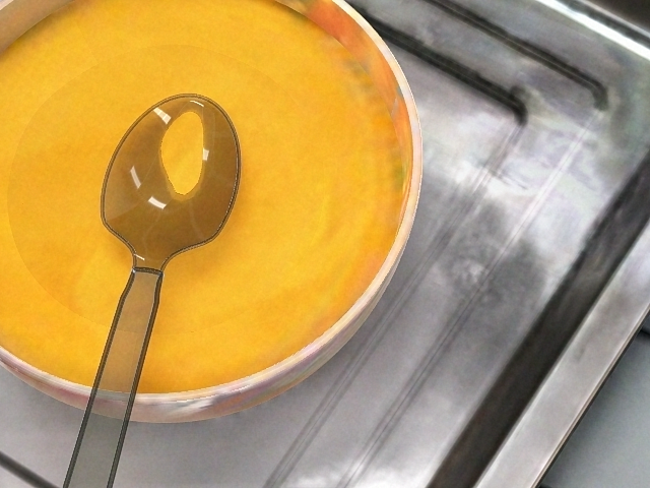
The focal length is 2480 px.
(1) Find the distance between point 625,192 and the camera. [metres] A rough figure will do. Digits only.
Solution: 0.61
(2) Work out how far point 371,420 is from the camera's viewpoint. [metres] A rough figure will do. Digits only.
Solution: 0.59
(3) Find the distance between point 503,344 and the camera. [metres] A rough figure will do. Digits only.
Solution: 0.60
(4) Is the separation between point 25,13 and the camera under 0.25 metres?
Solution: No
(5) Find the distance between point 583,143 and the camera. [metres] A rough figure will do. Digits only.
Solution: 0.62
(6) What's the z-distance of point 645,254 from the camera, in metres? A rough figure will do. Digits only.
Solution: 0.59
